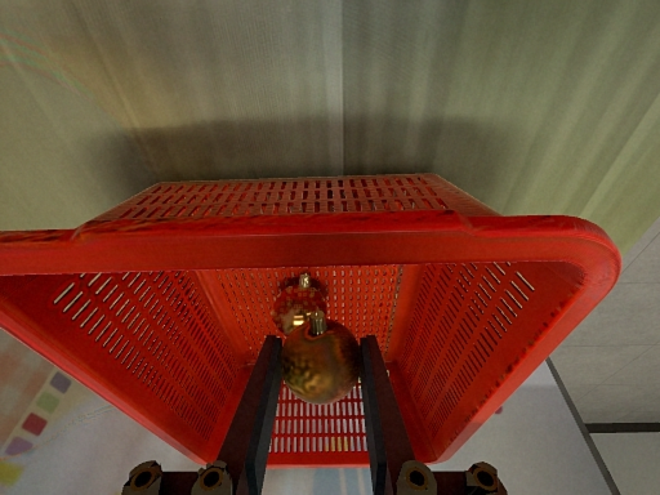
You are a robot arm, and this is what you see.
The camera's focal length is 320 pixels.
how far away is the gold ball ornament at x=317, y=346 from the camera in this shot
Answer in a sentence. Answer: It's roughly 0.135 m from the lens.
For the spot at x=270, y=217 and the red plastic basket at x=459, y=359, whose distance to the camera is larger? Answer in a sentence. Answer: The red plastic basket at x=459, y=359 is further away.
Of the spot at x=410, y=380 and the spot at x=262, y=199, which one is farther from the camera? Answer in a sentence. Answer: The spot at x=410, y=380 sits farther back.
Could you tell me how far apart the gold ball ornament at x=317, y=346 and the red plastic basket at x=459, y=359 really are? Tell me briefly. Answer: About 0.155 m apart.
Please compare the spot at x=183, y=326 and the spot at x=311, y=401 and say which is nearer to the camera. Answer in a sentence. Answer: The nearer one is the spot at x=311, y=401.
